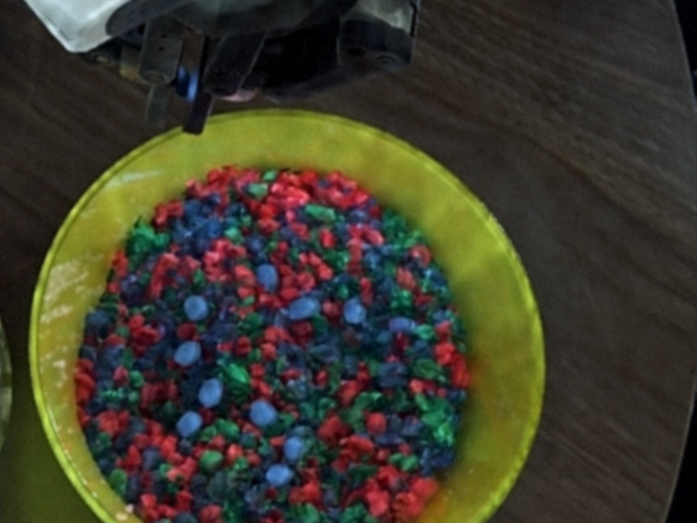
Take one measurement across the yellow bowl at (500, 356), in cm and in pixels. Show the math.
Real size ≈ 17.6 cm
Edges: (54, 239), (519, 472)
Size in the image = sqrt((519 - 54)^2 + (472 - 239)^2) = 520 px
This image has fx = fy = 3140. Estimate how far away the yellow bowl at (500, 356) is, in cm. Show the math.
Depth = focal length * real size / size in the image = 3140 * 17.6 / 520 = 106.3 cm
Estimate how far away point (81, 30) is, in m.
0.831
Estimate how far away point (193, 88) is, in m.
1.029
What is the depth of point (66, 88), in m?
1.153
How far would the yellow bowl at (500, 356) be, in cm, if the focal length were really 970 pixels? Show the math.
Depth = focal length * real size / size in the image = 970 * 17.6 / 520 = 32.8 cm
